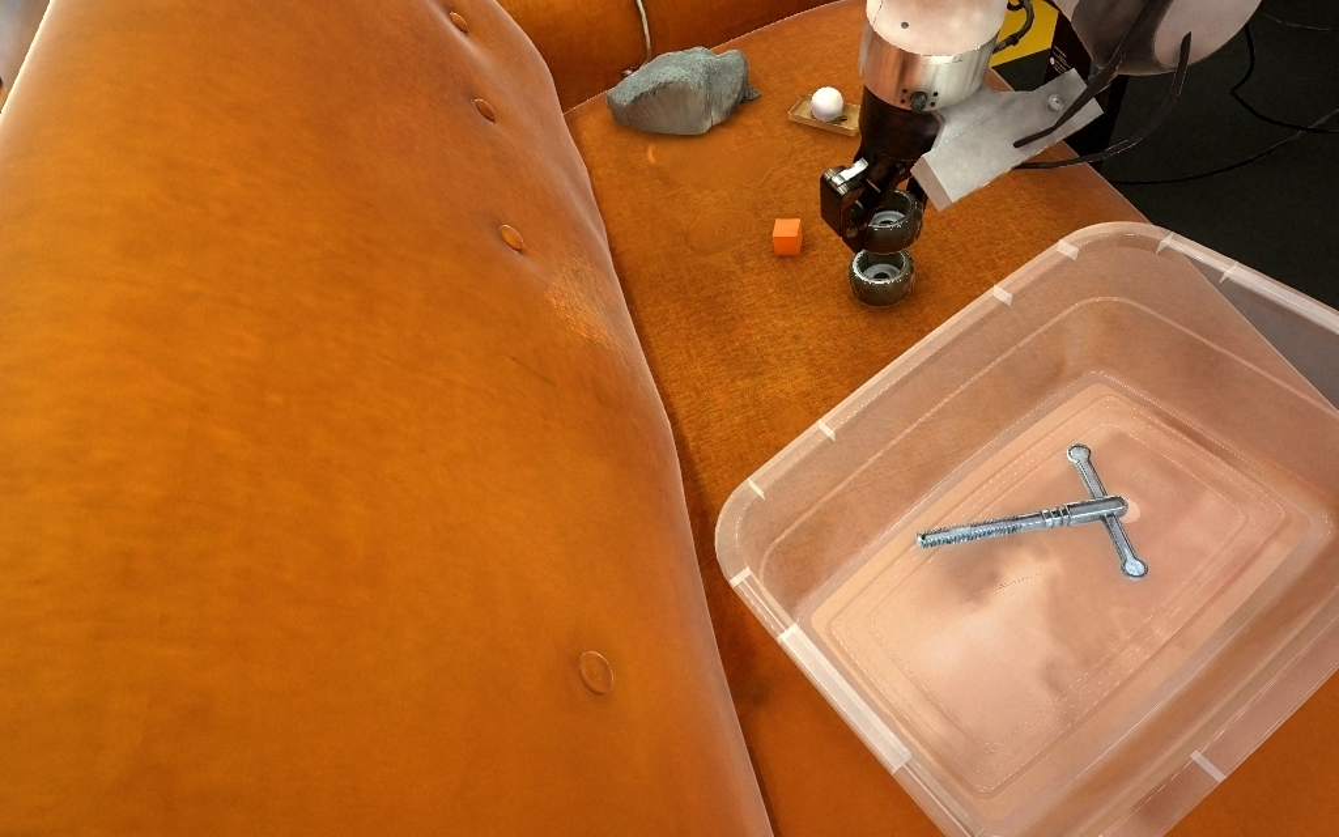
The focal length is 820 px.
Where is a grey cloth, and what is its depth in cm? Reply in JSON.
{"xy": [668, 90], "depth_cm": 94.6}
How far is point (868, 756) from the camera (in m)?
0.560
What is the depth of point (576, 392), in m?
0.547
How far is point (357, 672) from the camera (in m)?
0.315
